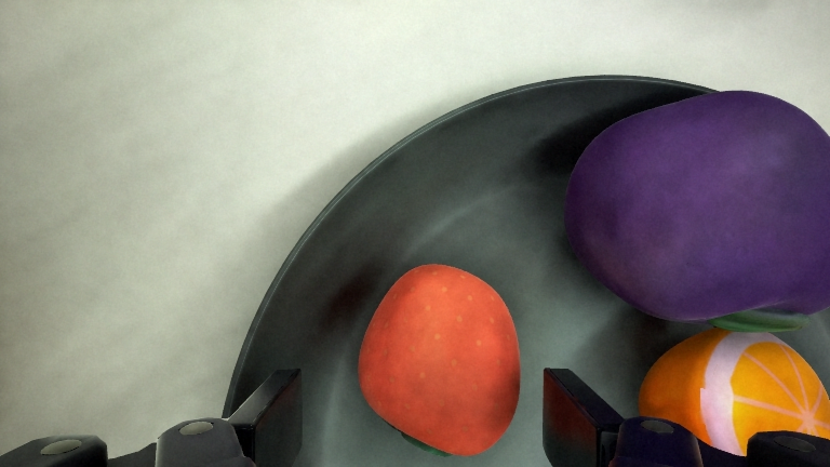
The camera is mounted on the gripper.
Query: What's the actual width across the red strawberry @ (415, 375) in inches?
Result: 1.8
